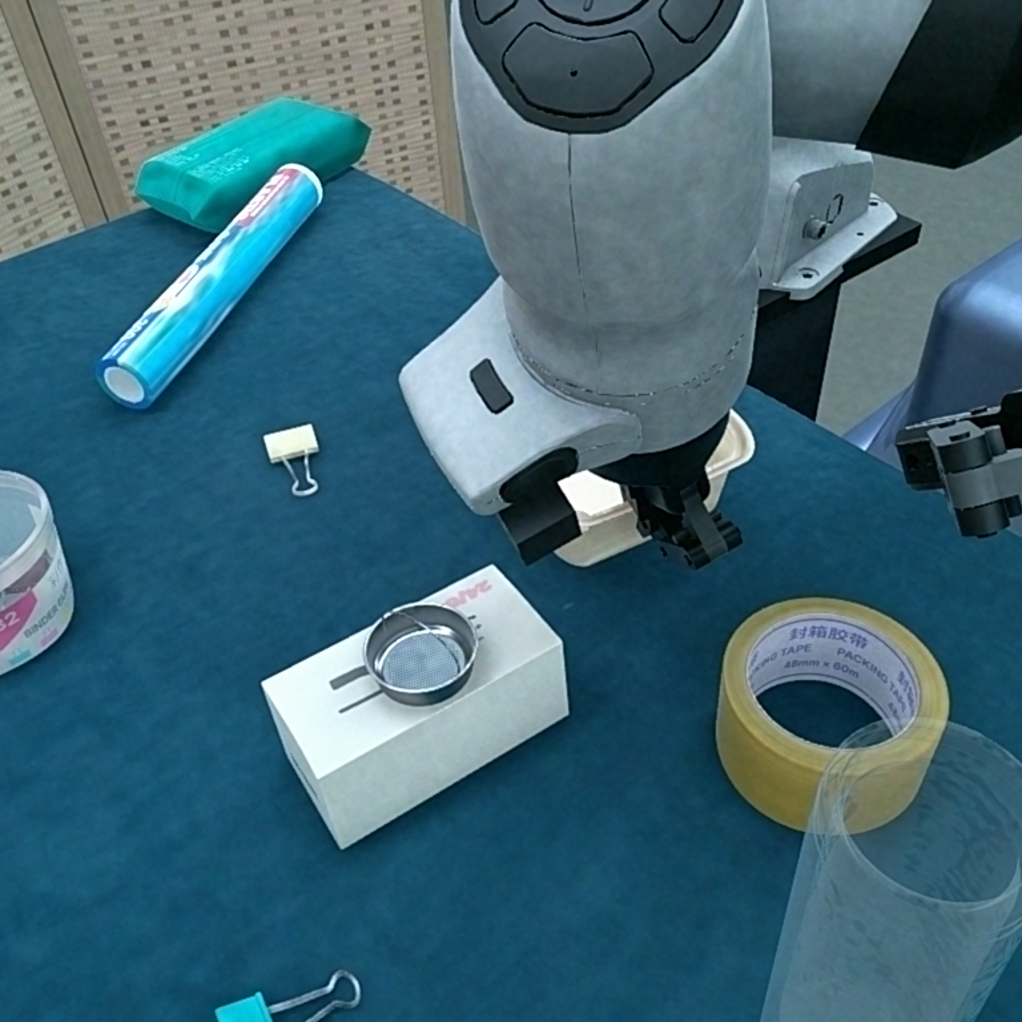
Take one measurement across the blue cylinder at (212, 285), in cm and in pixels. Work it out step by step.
Actual size ≈ 4.2 cm
Opposite edges: (190, 266), (234, 305)
Size in the image = √((234 − 190)² + (305 − 266)²) = 59 px
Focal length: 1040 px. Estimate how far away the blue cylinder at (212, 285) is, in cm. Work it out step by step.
Depth = focal length × actual size ÷ size in the image = 1040 × 4.2 ÷ 59 = 74.0 cm
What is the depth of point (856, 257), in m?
0.806
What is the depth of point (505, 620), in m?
0.493
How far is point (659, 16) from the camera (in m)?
0.241
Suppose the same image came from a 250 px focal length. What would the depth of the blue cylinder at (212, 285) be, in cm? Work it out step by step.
Depth = focal length × actual size ÷ size in the image = 250 × 4.2 ÷ 59 = 17.8 cm
